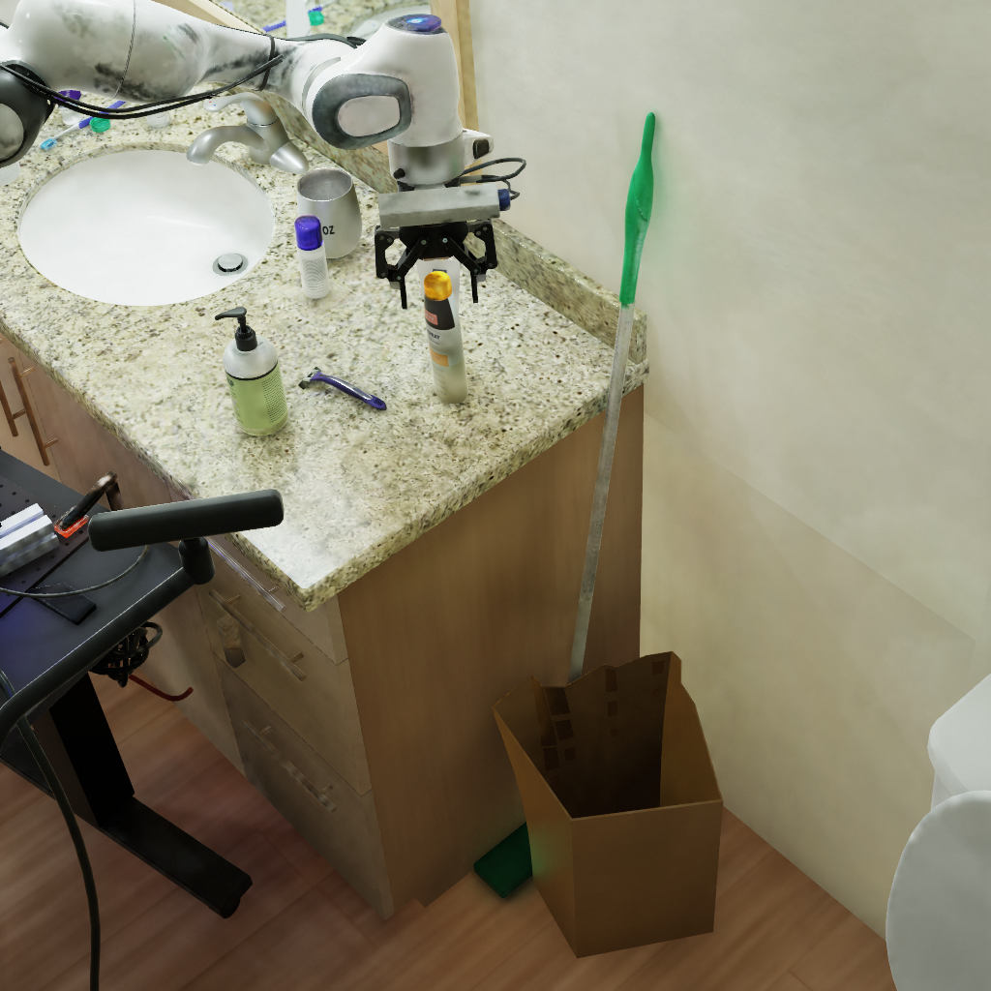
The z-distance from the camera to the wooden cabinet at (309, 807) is 2.6 metres.
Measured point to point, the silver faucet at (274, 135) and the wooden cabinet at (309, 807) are 1.0 metres apart.
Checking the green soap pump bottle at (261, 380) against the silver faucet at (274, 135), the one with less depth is the green soap pump bottle.
